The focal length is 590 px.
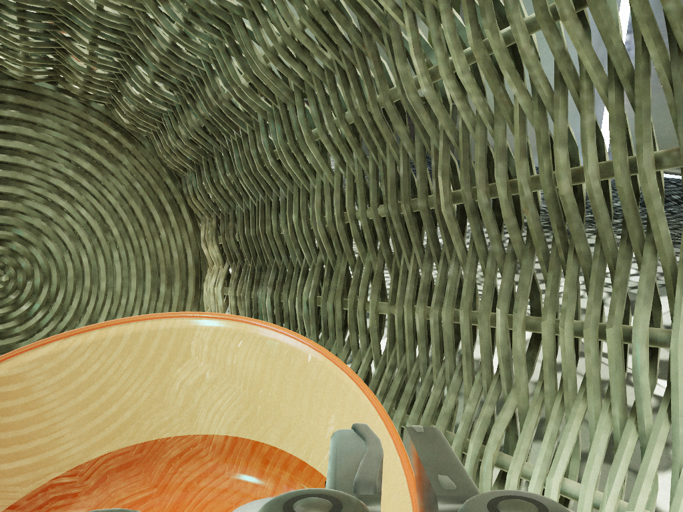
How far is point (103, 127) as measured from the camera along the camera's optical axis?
27.6 cm

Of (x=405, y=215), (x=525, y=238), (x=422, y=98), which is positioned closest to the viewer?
(x=405, y=215)

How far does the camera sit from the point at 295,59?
174 mm

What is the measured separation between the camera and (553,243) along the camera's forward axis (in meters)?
0.127

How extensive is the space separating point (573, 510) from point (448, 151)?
0.154 m

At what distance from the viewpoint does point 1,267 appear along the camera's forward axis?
10.16 inches

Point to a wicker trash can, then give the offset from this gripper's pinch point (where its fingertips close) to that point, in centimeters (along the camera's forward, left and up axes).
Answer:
(70, 191), offset (16.7, 13.1, 7.0)

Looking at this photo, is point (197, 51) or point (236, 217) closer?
point (197, 51)

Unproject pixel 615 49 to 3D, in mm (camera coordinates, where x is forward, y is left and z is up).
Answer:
(105, -49, 37)

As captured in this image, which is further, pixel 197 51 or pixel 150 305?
pixel 150 305

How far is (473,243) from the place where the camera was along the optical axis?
14.6cm

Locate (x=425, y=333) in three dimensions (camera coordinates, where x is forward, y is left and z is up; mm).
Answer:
(159, -23, -21)

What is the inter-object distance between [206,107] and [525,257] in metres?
0.143

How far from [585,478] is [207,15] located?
0.163 meters

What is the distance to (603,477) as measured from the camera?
24.1cm

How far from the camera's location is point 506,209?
0.132 meters

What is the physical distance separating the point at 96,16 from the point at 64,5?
0.013m

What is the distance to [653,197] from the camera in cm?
10.5
